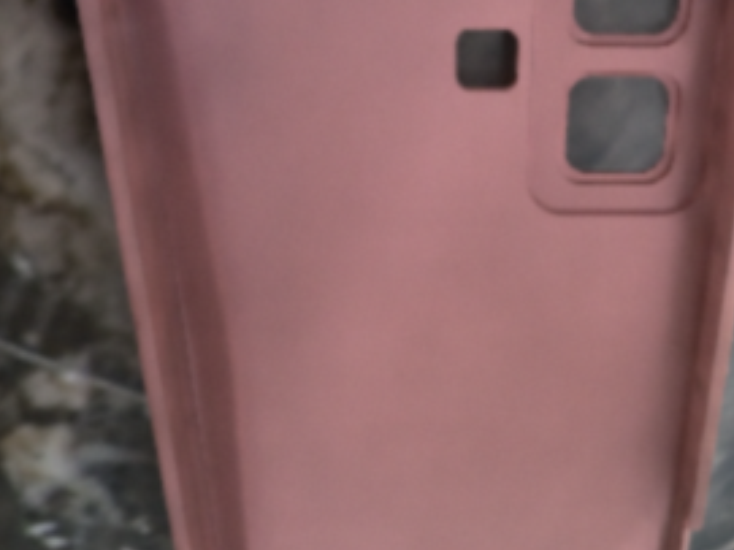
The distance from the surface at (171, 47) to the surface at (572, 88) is 4.8 cm.
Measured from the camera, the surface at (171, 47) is 11.1 cm away.
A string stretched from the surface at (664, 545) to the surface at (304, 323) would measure 6.6 cm.
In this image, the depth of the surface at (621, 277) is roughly 12.0 cm.
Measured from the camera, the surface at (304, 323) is 12.7 cm away.
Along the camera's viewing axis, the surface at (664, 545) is 14.0 cm out.
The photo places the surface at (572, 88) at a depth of 11.4 cm.
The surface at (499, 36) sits 11.2 cm from the camera.
